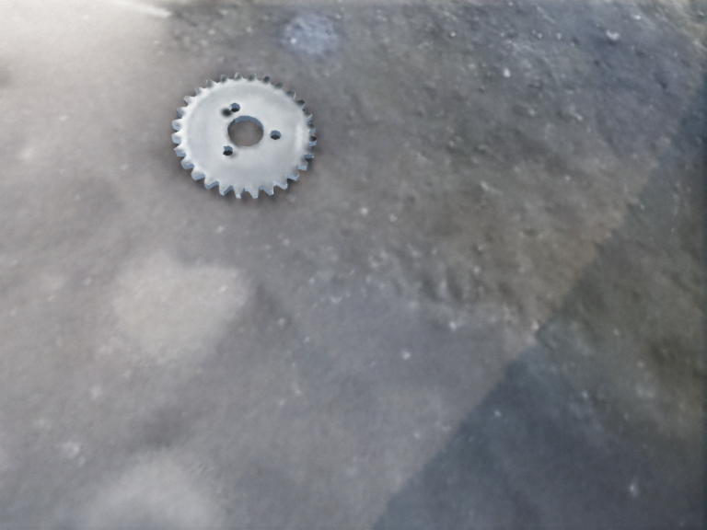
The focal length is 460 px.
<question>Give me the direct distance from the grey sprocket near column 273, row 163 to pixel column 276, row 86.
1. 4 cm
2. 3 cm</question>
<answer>1. 4 cm</answer>
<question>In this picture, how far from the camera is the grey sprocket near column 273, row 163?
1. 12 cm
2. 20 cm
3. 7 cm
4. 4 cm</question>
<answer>2. 20 cm</answer>
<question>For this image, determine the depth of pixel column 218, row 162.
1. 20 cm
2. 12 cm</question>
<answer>1. 20 cm</answer>
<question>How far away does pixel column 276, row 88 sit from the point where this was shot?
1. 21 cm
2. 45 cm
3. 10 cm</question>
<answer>1. 21 cm</answer>
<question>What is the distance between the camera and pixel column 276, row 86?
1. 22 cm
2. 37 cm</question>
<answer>1. 22 cm</answer>
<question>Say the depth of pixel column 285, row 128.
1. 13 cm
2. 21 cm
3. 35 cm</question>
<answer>2. 21 cm</answer>
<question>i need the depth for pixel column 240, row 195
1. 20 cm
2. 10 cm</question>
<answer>1. 20 cm</answer>
